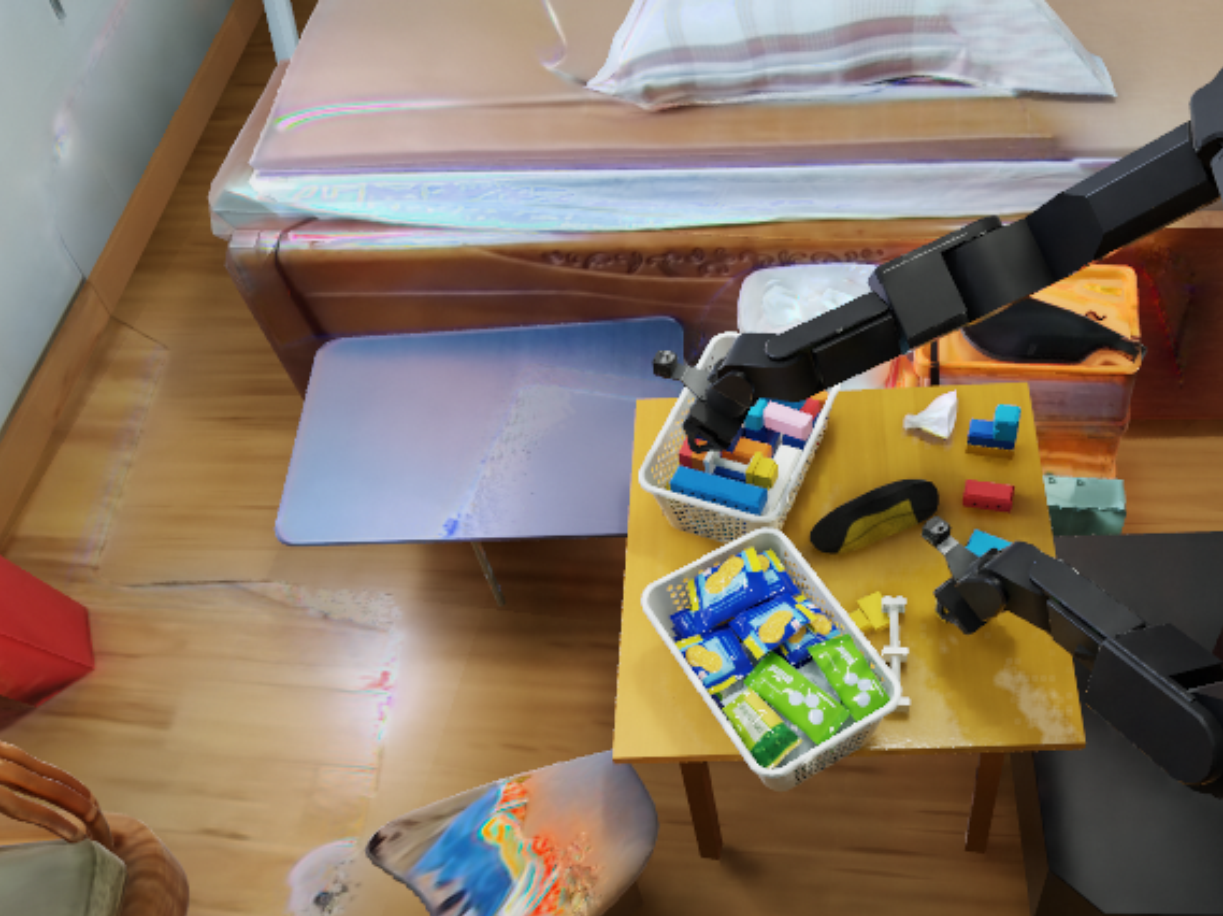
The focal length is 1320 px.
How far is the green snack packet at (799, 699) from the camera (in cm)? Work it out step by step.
Physical size ≈ 12.6 cm
Opposite edges: (757, 664), (836, 730)
Size in the image = √((836 - 757)² + (730 - 664)²) = 103 px
Depth = focal length · physical size / size in the image = 1320 · 12.6 / 103 = 161.5 cm
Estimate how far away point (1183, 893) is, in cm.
170.5
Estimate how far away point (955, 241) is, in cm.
154.0
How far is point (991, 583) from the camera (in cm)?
151.0
